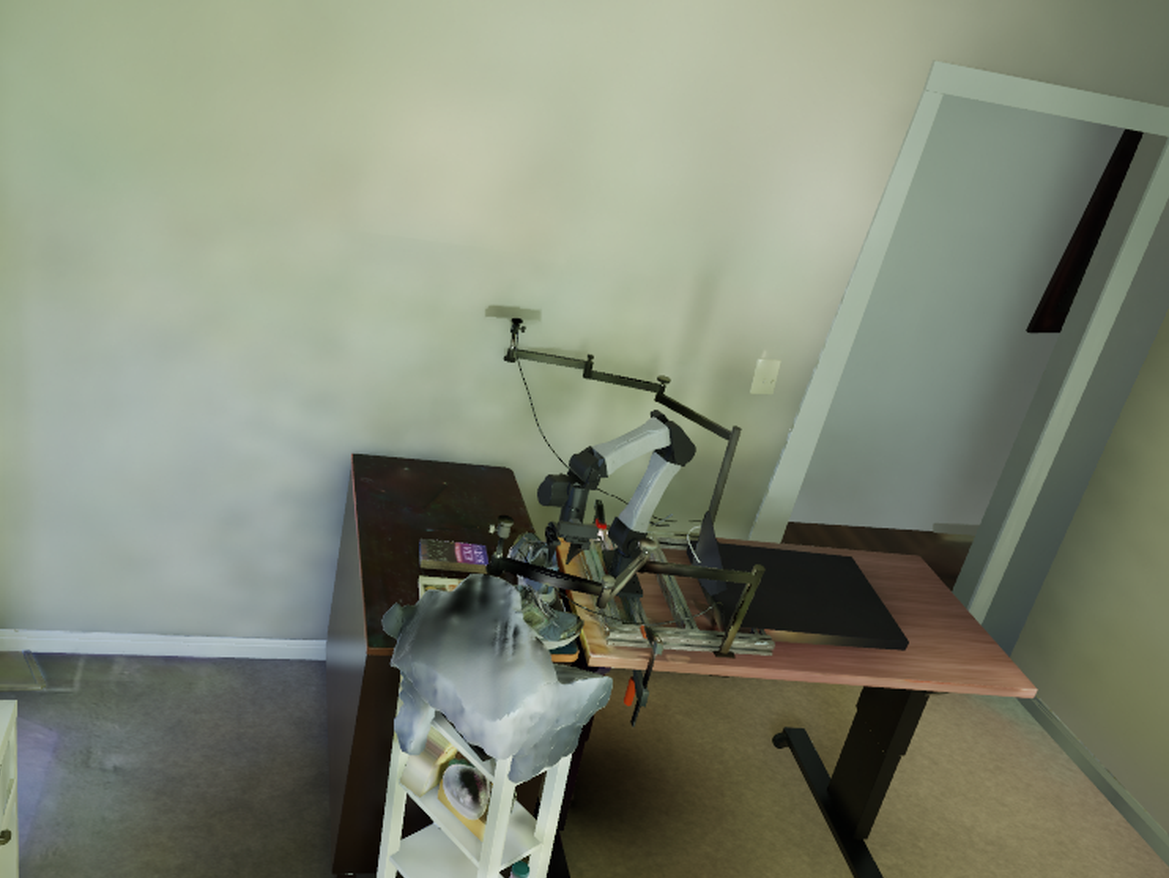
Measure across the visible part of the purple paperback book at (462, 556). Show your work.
Actual size ≈ 17.3 cm
Opposite edges: (419, 553), (488, 559)
Size in the image = √((488 − 419)² + (559 − 553)²) = 69 px
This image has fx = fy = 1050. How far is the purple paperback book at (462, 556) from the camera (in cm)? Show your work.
Depth = focal length × actual size / size in the image = 1050 × 17.3 / 69 = 263.3 cm
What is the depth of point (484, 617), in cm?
196.8
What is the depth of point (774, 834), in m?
3.04
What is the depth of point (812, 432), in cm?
334.9
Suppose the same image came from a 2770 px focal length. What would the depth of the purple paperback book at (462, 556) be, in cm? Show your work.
Depth = focal length × actual size / size in the image = 2770 × 17.3 / 69 = 694.5 cm
